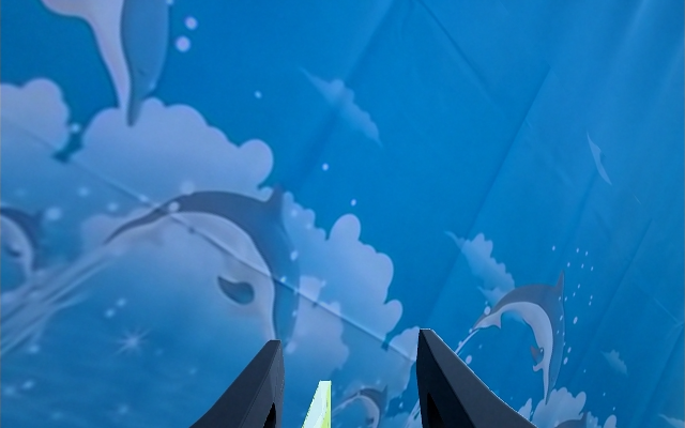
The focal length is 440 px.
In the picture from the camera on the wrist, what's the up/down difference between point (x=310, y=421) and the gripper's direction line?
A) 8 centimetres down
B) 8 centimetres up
A)
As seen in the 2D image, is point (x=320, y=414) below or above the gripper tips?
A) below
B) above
A)
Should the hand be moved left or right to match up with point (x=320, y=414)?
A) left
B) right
A)
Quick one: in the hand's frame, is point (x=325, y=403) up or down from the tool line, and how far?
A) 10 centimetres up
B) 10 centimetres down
B)
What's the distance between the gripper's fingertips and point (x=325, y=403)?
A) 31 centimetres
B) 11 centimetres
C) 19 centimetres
B)
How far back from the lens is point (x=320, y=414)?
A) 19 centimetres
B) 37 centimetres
A)
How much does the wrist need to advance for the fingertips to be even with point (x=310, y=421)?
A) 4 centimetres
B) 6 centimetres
A)
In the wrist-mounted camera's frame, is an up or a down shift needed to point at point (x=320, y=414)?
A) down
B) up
A)
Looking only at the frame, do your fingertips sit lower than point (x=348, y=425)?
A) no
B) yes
A)
